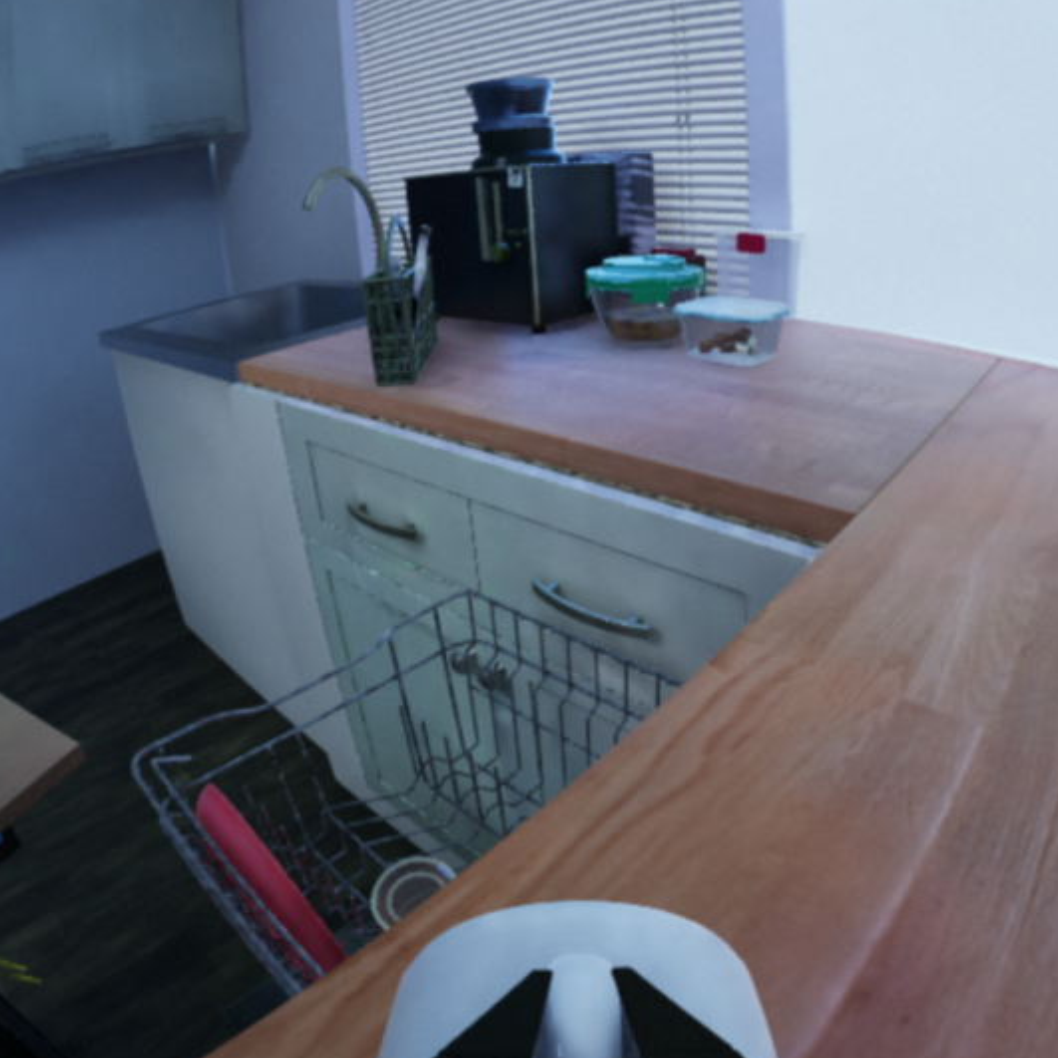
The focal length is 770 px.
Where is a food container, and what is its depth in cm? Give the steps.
Pixel: (730, 337)
Edge pixels: (681, 325), (778, 336)
Size in the image = sqrt((778 - 681)**2 + (336 - 325)**2) = 98 px
Real size ~ 12.6 cm
Depth = focal length * real size / size in the image = 770 * 12.6 / 98 = 99.0 cm
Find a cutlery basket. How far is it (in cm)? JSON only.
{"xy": [371, 295], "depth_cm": 91.8}
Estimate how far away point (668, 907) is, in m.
0.257
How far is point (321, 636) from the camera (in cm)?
123.8
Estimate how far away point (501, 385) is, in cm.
90.8
